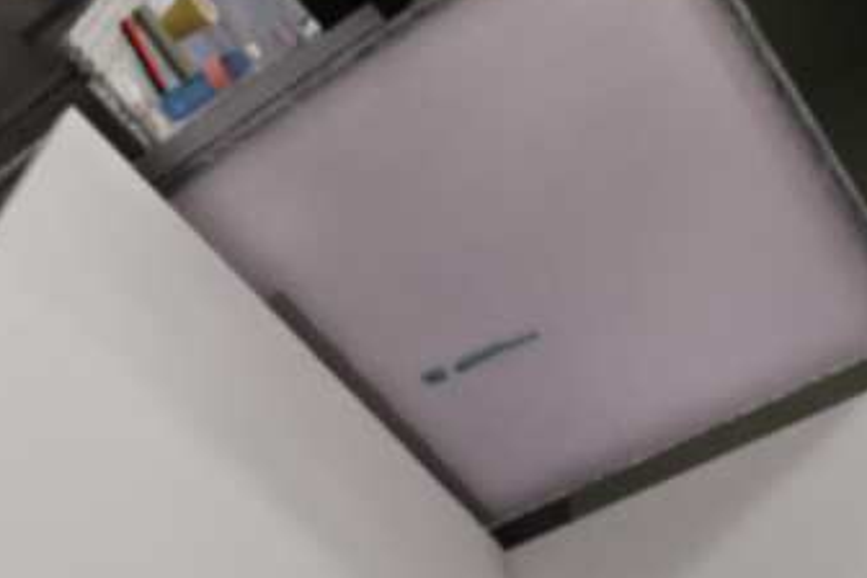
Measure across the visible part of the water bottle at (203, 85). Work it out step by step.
Physical span ≈ 21.6 cm
Edges: (165, 113), (257, 48)
Span in the image = √((257 - 165)² + (113 - 48)²) = 113 px
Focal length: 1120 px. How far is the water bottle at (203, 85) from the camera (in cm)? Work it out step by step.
Distance from the camera = focal length · physical span / span in the image = 1120 · 21.6 / 113 = 214.1 cm
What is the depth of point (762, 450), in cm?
214.4
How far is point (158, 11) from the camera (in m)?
2.303
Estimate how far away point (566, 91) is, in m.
1.903
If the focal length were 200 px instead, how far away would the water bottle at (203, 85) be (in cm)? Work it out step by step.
Distance from the camera = focal length · physical span / span in the image = 200 · 21.6 / 113 = 38.2 cm
